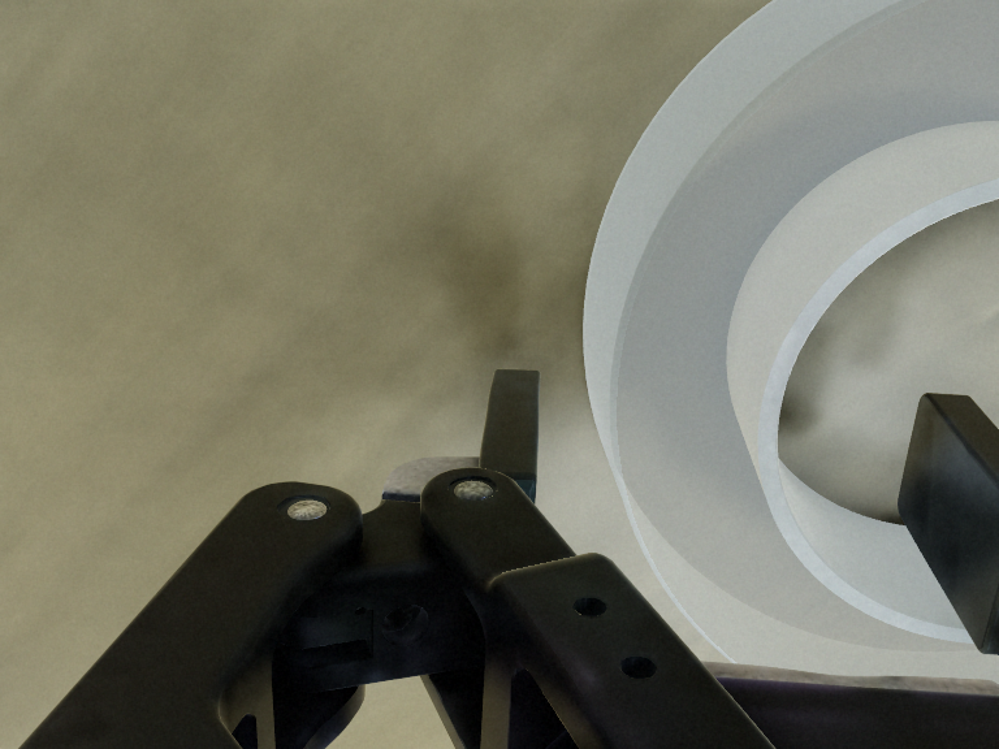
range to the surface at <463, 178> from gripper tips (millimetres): 57
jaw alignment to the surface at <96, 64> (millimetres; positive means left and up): [+99, +54]
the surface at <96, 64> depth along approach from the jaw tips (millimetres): 15
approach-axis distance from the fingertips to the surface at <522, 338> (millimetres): 17
